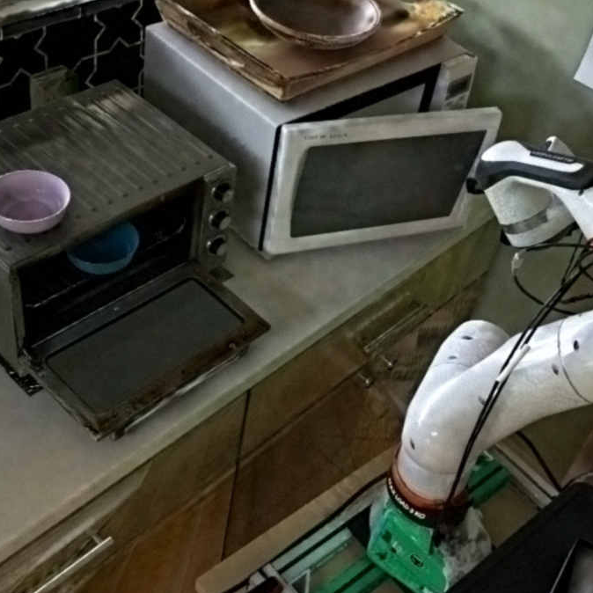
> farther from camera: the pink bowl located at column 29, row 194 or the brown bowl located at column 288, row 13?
The brown bowl.
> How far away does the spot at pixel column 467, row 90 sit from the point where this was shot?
Approx. 1.79 metres.
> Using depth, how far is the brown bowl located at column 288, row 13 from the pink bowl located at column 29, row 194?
Approx. 0.67 metres.
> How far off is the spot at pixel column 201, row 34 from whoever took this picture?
Approx. 1.64 metres.
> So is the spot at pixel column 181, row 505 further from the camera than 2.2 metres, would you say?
No.
